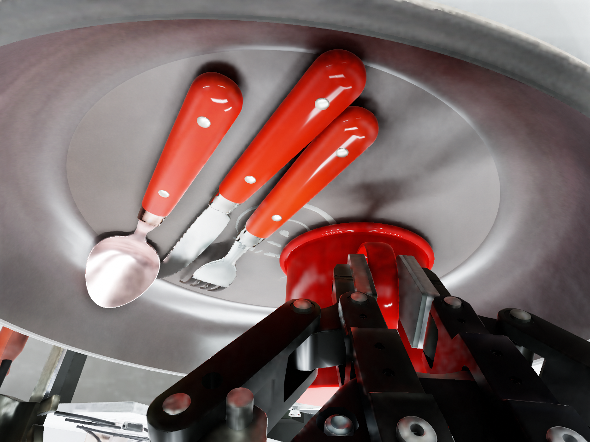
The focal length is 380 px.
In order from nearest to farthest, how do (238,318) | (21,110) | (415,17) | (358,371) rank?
(415,17) → (358,371) → (21,110) → (238,318)

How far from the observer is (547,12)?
113 mm

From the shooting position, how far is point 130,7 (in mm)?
62

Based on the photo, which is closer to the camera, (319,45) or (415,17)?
(415,17)

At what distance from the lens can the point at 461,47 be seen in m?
0.064

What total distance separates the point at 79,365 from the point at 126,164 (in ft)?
4.981

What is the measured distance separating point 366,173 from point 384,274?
0.151ft

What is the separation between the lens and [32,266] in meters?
0.215

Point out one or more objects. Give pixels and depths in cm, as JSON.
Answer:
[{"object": "fork", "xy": [303, 173], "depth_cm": 15.5}, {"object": "red handled knife", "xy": [333, 74], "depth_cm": 11.7}, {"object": "red handled utensil", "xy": [121, 268], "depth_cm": 24.5}]

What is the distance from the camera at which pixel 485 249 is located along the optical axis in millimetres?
217

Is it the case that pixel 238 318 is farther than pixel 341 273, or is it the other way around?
pixel 238 318

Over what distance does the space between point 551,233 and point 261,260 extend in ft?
0.516

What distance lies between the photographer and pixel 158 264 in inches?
9.38

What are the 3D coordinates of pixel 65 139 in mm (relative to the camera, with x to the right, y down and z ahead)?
(-98, -35, 163)

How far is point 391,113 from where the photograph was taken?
14.2 cm

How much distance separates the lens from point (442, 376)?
0.092 meters

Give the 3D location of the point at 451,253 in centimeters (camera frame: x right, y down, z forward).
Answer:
(9.2, 1.9, 22.4)
